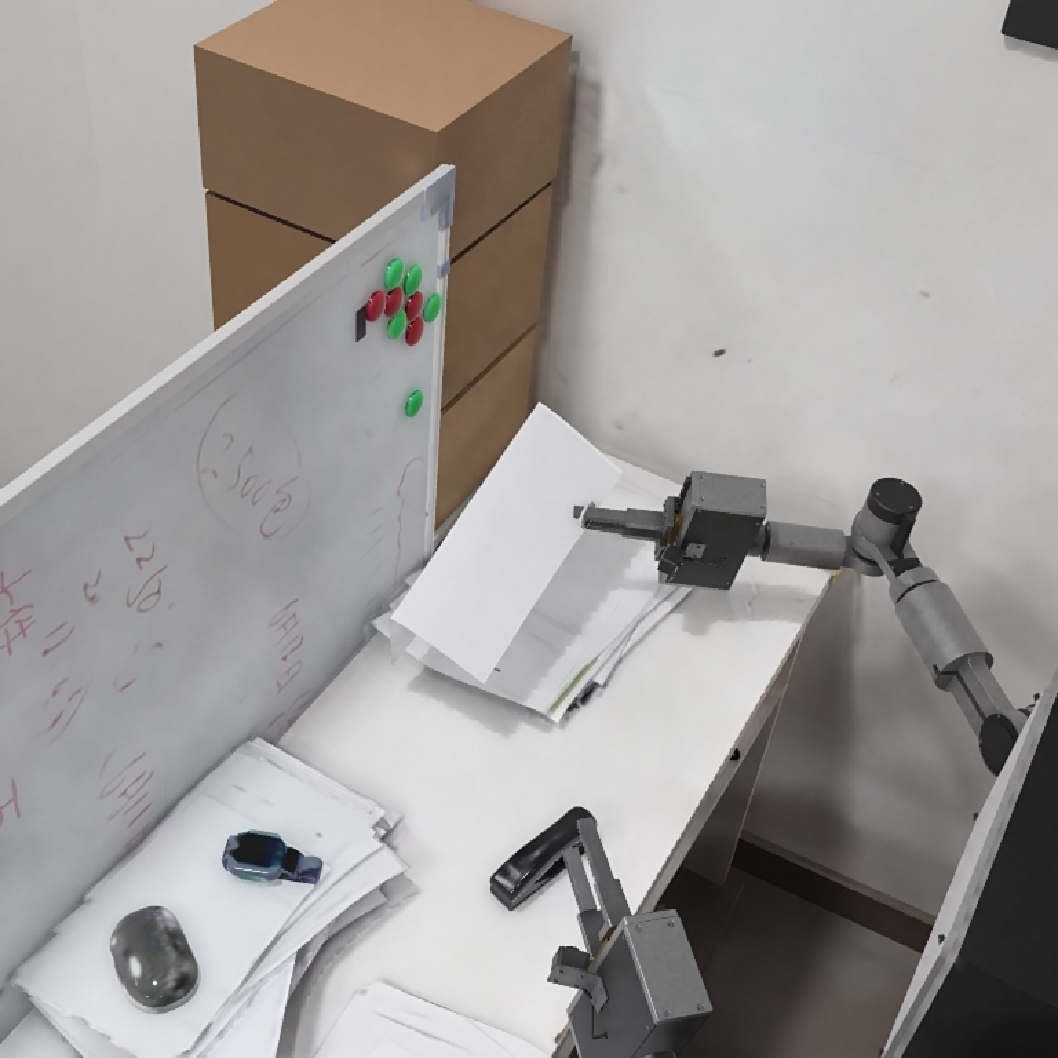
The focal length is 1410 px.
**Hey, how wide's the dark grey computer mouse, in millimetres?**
approx. 61 millimetres

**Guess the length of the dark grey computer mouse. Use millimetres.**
approx. 91 millimetres

